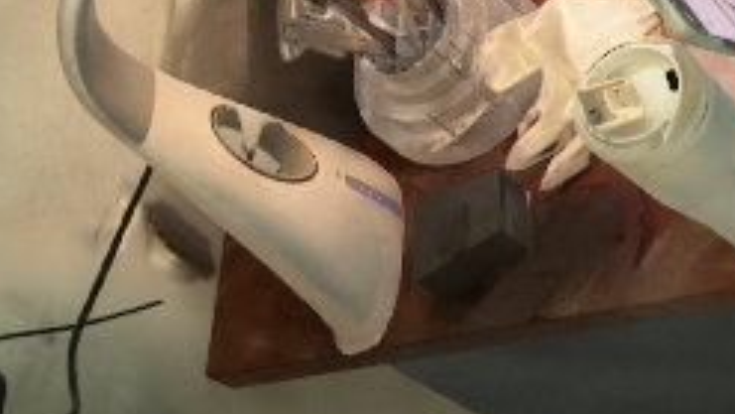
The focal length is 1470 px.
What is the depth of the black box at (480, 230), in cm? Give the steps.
True size ≈ 9.4 cm
Endpoints: (414, 256), (529, 212)
Size in pixels = √((529 − 414)² + (256 − 212)²) = 123 px
Depth = focal length × true size / size in pixels = 1470 × 9.4 / 123 = 112.3 cm
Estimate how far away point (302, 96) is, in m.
1.218
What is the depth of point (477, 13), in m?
1.160
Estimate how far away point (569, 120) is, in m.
1.122
